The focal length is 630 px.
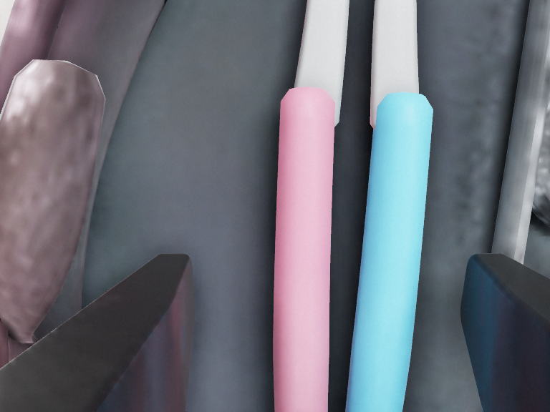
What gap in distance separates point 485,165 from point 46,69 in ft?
0.199

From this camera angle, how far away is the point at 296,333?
8.2 cm

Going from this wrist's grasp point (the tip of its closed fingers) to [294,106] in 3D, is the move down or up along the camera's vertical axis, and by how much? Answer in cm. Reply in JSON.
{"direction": "up", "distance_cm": 2.4}

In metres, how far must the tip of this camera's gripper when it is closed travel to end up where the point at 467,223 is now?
0.024

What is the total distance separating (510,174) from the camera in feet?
0.291

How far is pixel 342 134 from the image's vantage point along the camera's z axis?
3.60 inches

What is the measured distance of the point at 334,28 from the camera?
8.4 centimetres

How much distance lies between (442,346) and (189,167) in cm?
4.6

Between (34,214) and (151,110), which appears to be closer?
(34,214)

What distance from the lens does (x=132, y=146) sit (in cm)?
9.1

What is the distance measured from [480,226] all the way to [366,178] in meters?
0.018

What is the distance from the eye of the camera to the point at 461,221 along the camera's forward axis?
9.2 centimetres

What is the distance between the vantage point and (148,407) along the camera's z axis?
0.200ft

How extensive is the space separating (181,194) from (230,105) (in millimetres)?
15

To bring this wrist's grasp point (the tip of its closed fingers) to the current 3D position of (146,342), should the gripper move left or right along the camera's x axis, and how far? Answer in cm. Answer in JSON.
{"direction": "left", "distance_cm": 1.9}

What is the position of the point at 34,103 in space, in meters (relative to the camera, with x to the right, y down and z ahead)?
(-0.026, -0.011, 0.068)

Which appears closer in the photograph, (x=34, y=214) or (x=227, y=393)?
(x=34, y=214)

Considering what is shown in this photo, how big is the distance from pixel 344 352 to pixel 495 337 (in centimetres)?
2.7

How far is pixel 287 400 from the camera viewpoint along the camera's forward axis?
8.3cm

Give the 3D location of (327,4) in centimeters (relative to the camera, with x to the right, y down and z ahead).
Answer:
(0.7, -2.7, 8.4)

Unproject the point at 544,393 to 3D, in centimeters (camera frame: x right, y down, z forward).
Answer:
(2.6, 1.8, 6.2)

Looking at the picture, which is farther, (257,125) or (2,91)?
(257,125)

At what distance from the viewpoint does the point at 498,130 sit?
0.301ft

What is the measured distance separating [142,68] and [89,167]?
2.7 centimetres

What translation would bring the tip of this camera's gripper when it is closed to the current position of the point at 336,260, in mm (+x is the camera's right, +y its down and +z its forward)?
(2, -3, 8)
